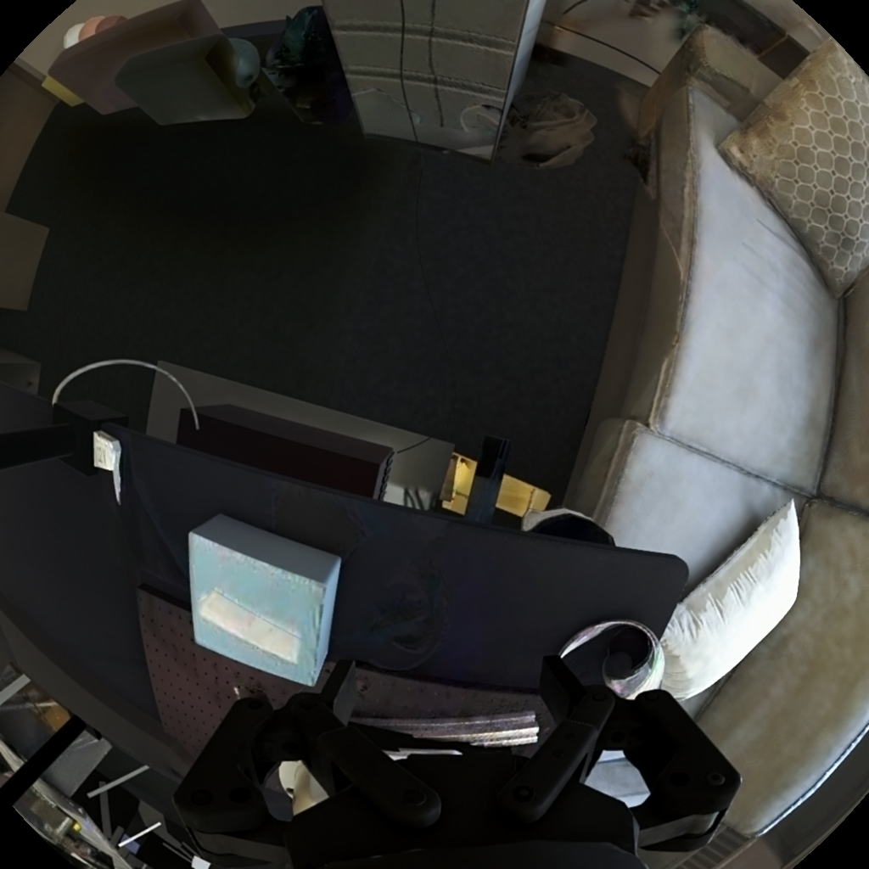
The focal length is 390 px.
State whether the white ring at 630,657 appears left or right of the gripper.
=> right
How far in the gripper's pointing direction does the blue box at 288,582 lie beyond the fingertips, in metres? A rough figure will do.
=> approximately 0.09m
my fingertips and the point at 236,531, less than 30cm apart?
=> yes
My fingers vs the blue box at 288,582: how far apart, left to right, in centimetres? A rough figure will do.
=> left 11cm
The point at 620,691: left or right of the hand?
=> right
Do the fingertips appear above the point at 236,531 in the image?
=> no
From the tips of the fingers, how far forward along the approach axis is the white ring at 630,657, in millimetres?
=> approximately 123mm
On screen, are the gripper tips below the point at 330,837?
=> no
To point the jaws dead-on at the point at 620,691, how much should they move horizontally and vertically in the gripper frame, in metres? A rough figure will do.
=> right 0.16m / down 0.11m
